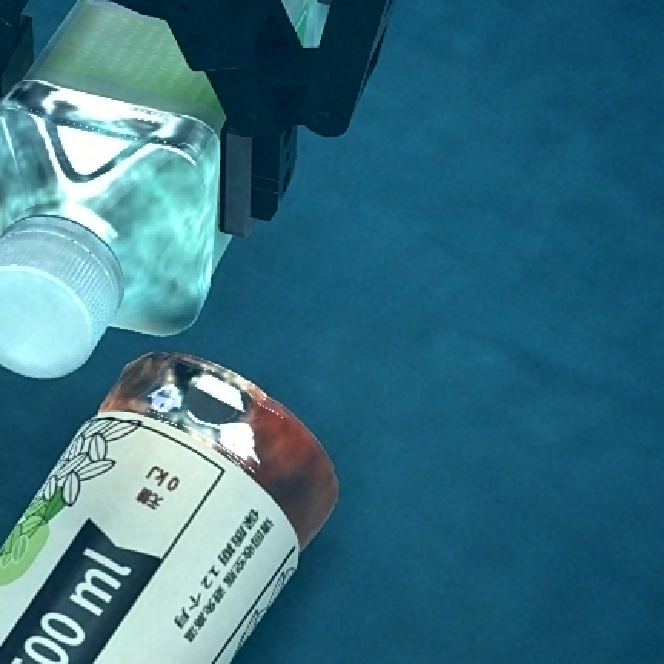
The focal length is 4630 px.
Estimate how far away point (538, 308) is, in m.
1.278
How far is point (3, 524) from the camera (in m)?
1.257
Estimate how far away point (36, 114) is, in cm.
109.9
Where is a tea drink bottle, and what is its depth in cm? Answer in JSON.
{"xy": [116, 514], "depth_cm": 118.0}
